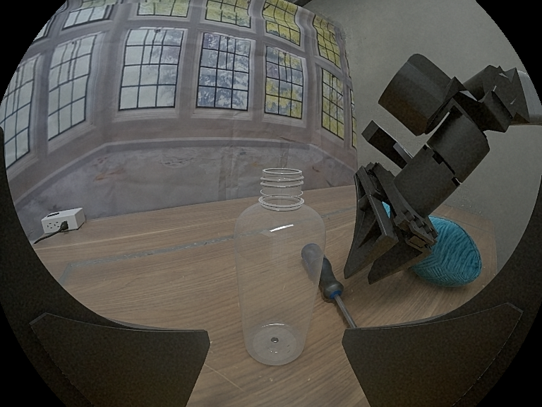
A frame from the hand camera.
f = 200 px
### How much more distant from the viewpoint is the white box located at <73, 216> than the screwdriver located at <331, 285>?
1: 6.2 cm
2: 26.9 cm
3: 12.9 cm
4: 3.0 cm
3

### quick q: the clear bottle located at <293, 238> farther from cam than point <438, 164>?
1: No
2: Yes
1

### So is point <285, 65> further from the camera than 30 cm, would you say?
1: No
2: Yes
2

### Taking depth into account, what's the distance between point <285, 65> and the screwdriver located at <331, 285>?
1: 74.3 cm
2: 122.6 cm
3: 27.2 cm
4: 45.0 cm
1

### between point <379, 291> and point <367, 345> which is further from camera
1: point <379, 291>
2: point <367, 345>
1

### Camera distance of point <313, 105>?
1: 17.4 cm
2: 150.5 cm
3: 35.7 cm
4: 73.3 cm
4

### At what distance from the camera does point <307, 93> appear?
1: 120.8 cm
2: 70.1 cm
2

